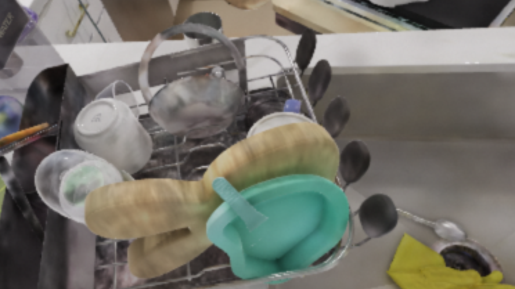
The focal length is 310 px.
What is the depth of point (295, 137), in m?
0.261
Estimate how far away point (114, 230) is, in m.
0.275
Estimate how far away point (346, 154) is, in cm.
34.5
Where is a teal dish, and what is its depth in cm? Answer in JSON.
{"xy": [313, 221], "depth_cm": 32.8}
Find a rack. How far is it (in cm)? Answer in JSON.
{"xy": [15, 282], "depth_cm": 32.4}
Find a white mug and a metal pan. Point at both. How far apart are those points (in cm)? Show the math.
White mug: pixel (111, 143), depth ~ 37.9 cm
Metal pan: pixel (197, 104), depth ~ 38.0 cm
Difference across the image ~ 11.5 cm
Depth difference = 38.0 - 37.9 = 0.1 cm
Distance = sqrt(difference across the image**2 + depth difference**2) = sqrt(11.5**2 + 0.1**2) = 11.5 cm
